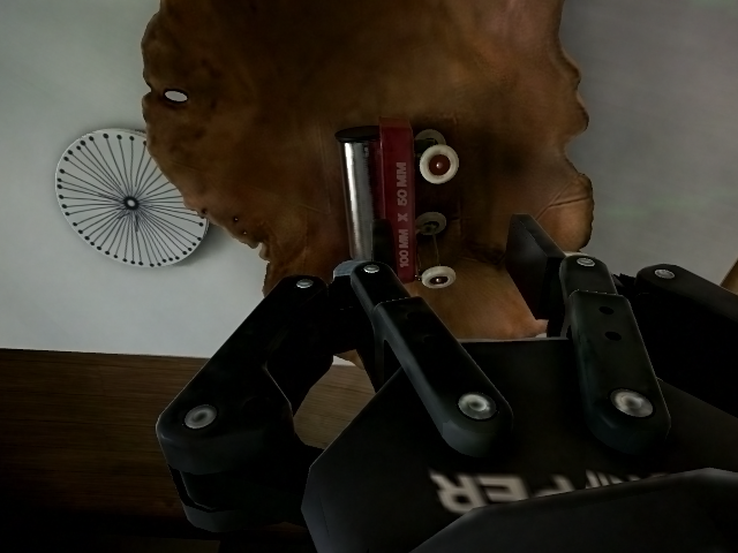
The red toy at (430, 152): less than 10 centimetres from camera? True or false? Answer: False.
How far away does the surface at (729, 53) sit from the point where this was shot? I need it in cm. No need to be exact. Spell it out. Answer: Twenty-eight centimetres.
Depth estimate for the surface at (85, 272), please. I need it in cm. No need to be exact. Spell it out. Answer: Thirty-five centimetres.
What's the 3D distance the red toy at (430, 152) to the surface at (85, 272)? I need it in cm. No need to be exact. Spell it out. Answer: Twenty-eight centimetres.
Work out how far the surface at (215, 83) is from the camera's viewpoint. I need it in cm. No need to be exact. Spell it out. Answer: Twenty-four centimetres.
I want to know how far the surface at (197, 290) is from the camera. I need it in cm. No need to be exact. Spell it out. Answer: Thirty-six centimetres.
